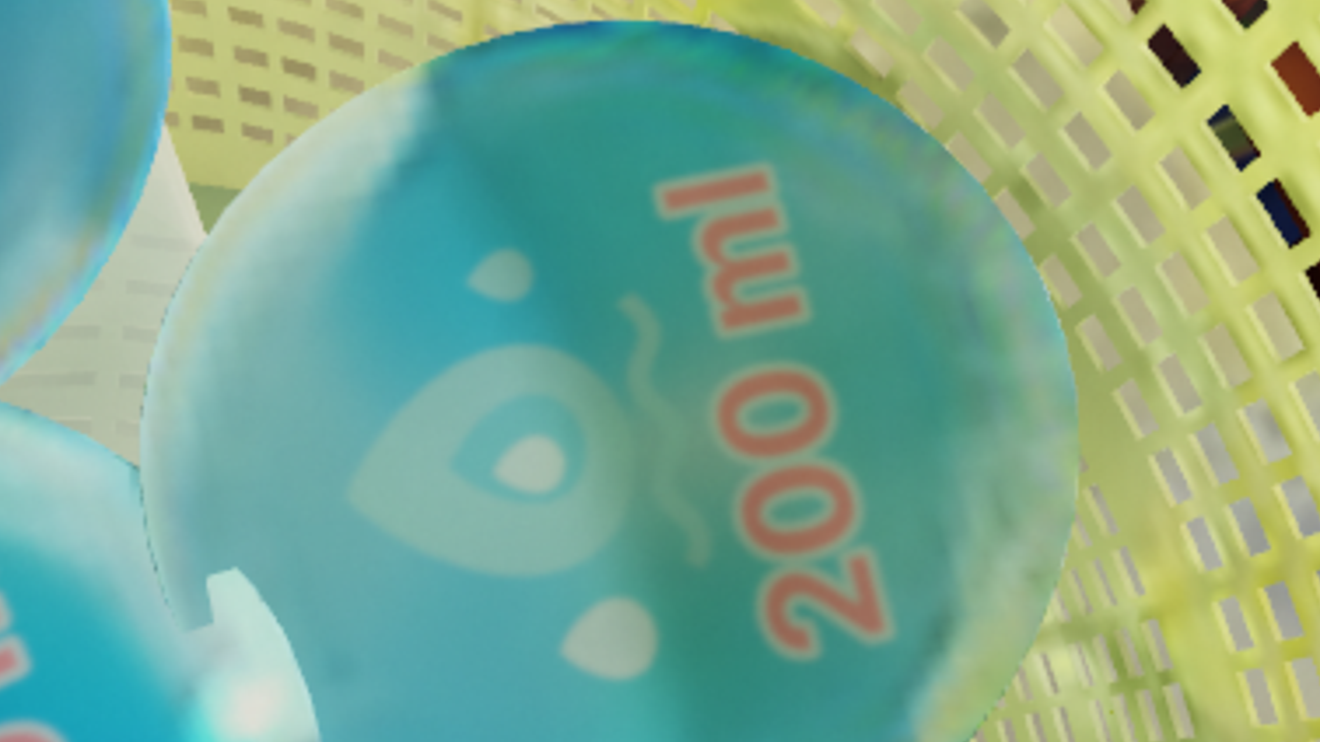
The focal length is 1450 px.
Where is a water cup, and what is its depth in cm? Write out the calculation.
Position in the image: (754, 502)
Edges: (311, 699), (975, 178)
Span in pixels = sqrt((975 - 311)**2 + (699 - 178)**2) = 844 px
Physical span ~ 6.6 cm
Distance = focal length * physical span / span in pixels = 1450 * 6.6 / 844 = 11.3 cm
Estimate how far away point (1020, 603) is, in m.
0.11
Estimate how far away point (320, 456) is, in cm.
11.1
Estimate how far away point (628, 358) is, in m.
0.11
